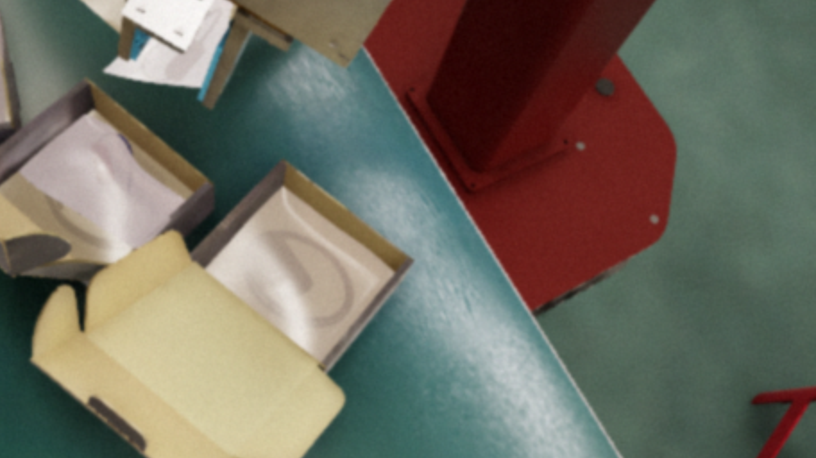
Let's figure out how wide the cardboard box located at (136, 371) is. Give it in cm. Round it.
14 cm
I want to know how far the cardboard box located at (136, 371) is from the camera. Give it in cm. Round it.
39 cm
